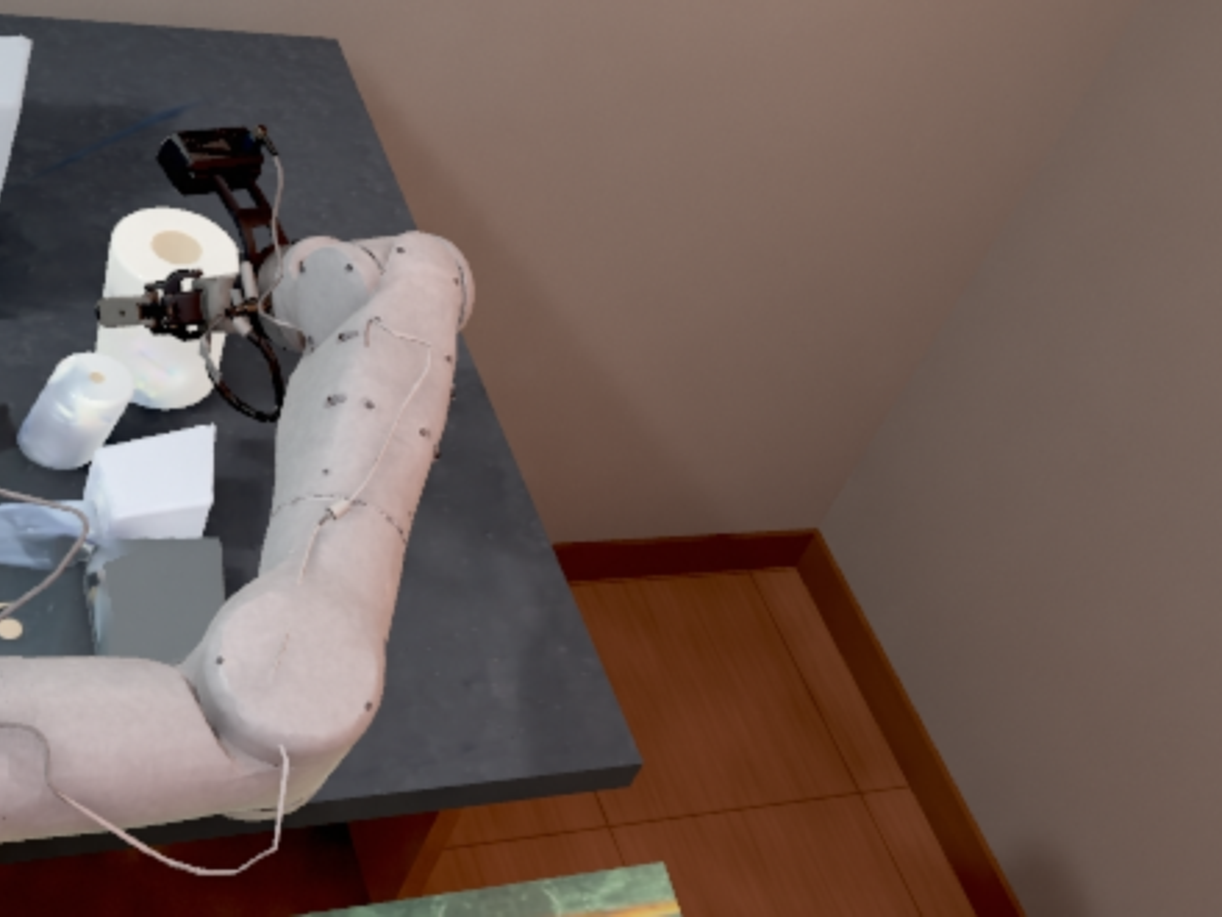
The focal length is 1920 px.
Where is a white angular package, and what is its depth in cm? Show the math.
Location: (137, 473)
Edge pixels: (86, 482), (213, 482)
Size in pixels = 213 - 86 = 127 px
True size ~ 9.7 cm
Distance = focal length * true size / size in pixels = 1920 * 9.7 / 127 = 146.6 cm
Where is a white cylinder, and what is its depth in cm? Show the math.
Location: (98, 379)
Edge pixels: (42, 466), (110, 355)
Size in pixels = sqrt((110 - 42)**2 + (466 - 355)**2) = 130 px
True size ~ 10.0 cm
Distance = focal length * true size / size in pixels = 1920 * 10.0 / 130 = 147.7 cm
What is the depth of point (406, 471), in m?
1.14
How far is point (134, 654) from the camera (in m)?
1.36
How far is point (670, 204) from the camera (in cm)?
241.1
